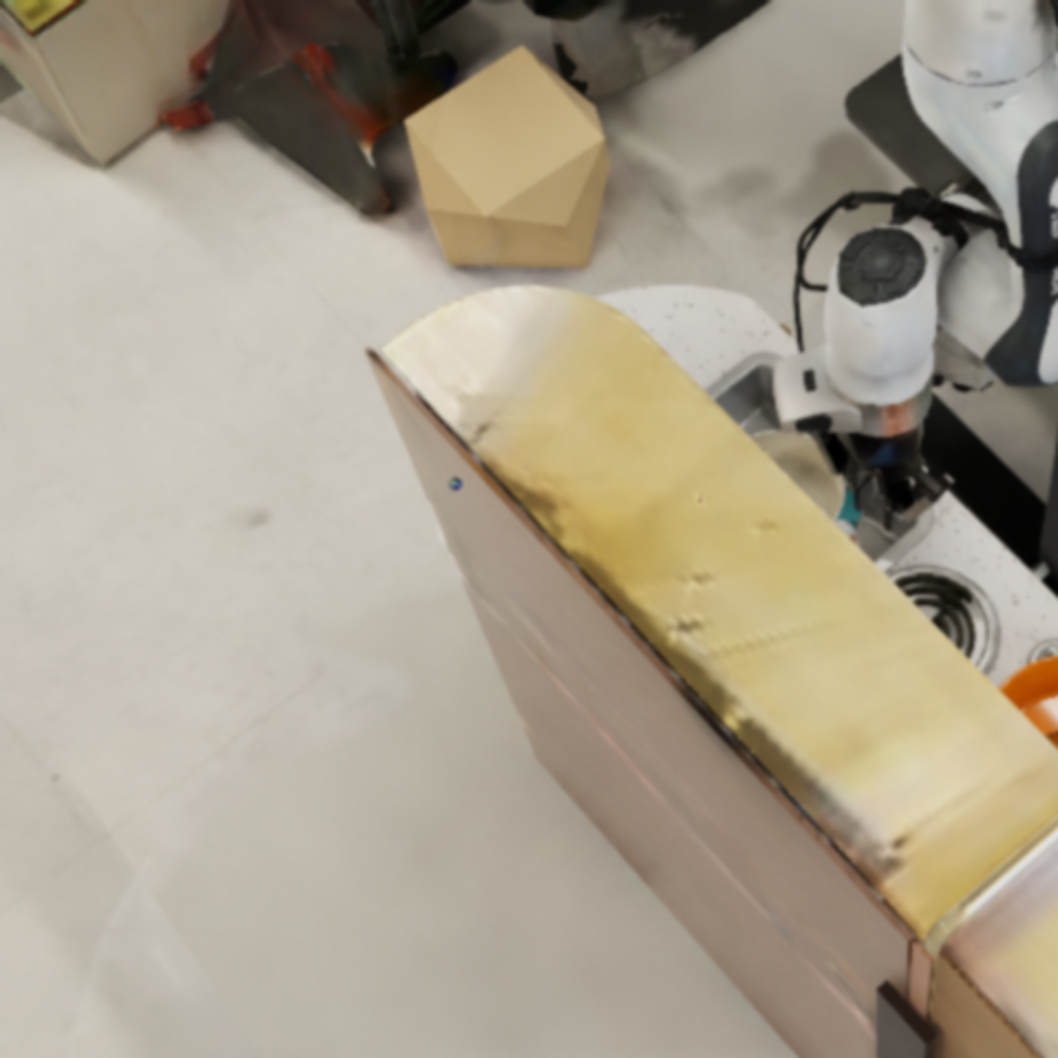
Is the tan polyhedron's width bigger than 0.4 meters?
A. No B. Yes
A

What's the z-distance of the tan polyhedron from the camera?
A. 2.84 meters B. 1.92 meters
A

